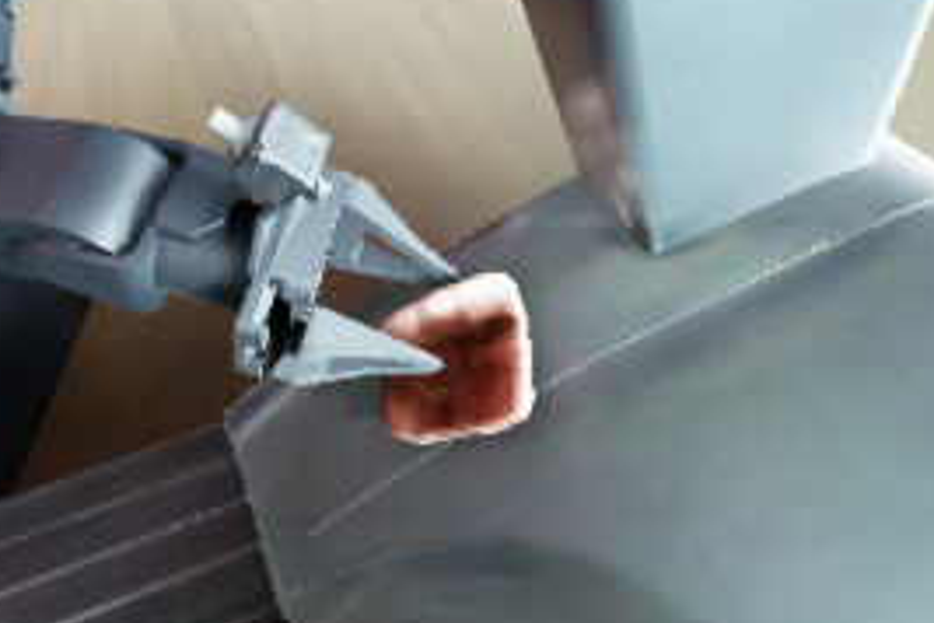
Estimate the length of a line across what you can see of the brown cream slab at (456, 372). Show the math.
Physical size ≈ 8.5 cm
Edge pixels: (456, 283), (456, 436)
Apparent size = 436 - 283 = 153 px
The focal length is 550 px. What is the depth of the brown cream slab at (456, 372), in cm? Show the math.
Depth = focal length * physical size / apparent size = 550 * 8.5 / 153 = 30.6 cm
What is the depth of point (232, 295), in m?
0.268
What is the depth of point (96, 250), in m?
0.246
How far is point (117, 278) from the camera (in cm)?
24.8
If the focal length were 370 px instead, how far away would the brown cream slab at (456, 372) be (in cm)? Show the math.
Depth = focal length * physical size / apparent size = 370 * 8.5 / 153 = 20.6 cm
